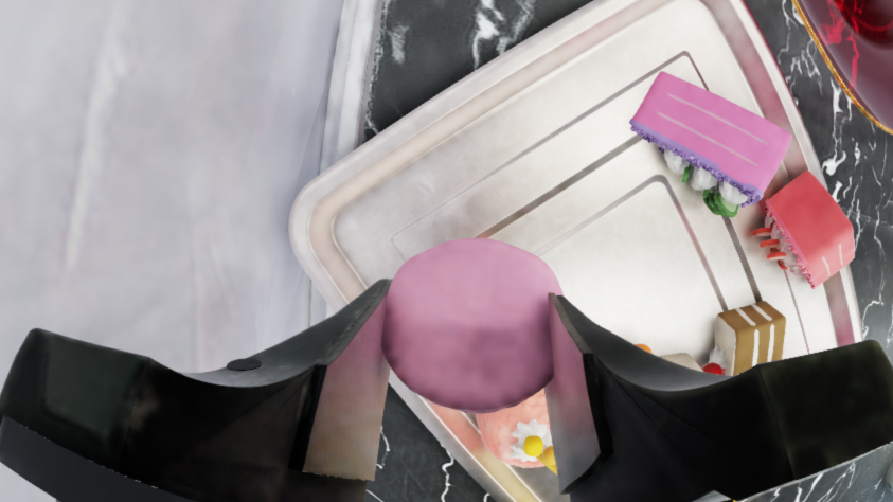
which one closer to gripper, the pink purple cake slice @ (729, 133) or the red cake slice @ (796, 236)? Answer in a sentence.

The pink purple cake slice, it's closer.

